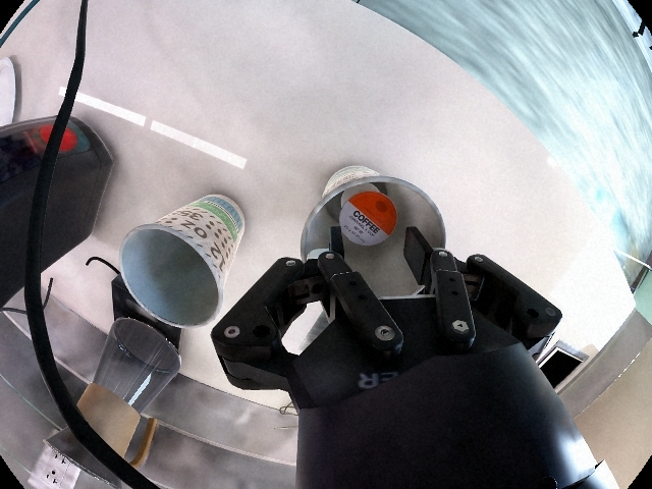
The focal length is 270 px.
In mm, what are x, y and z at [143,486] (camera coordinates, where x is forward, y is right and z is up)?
(29, -37, -49)

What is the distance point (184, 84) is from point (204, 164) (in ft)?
0.280

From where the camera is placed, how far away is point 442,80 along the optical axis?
0.200 metres

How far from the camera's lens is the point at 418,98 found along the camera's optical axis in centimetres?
21.0

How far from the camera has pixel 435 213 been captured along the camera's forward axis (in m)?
0.142

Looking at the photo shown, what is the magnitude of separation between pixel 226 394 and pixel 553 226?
0.587 meters

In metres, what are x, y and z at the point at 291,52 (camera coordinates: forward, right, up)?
(0.192, -0.030, 0.169)

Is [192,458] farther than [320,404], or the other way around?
[192,458]

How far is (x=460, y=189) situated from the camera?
0.249m

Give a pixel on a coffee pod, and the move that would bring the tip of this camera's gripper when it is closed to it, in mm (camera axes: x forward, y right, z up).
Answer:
[363,214], offset (27, -3, 19)

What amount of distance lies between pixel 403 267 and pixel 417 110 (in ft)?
0.476

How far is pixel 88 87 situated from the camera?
0.603 feet

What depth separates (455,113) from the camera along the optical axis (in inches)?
8.43

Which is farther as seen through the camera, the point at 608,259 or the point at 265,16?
the point at 608,259

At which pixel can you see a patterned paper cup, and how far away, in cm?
[163,262], 21.1 cm

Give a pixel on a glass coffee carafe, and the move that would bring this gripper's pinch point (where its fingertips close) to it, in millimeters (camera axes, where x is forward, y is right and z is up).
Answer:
(133, 373), offset (74, -271, -165)

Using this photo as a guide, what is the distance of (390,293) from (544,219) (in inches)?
10.17

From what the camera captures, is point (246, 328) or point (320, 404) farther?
point (246, 328)

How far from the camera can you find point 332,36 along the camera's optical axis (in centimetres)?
18.5

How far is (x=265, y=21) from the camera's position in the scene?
0.177m
